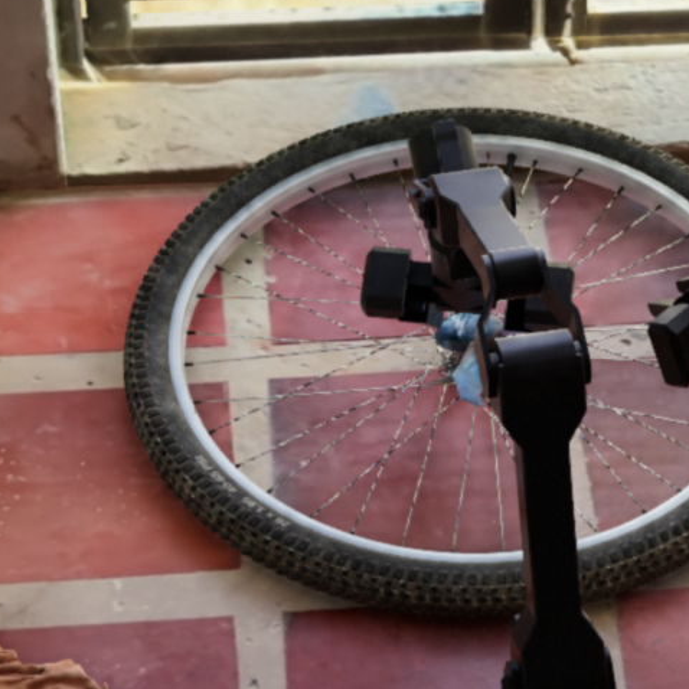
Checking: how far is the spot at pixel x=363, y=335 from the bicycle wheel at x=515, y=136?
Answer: 0.3 meters
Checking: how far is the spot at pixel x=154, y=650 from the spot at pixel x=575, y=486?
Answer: 0.4 meters
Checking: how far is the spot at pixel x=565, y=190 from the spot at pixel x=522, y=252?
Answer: 0.7 meters
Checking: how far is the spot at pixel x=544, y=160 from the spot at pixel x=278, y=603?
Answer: 0.6 meters
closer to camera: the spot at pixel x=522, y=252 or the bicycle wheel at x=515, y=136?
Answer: the spot at pixel x=522, y=252
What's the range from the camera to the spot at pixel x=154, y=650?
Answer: 2.9 meters
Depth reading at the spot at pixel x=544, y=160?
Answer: 3.3 meters
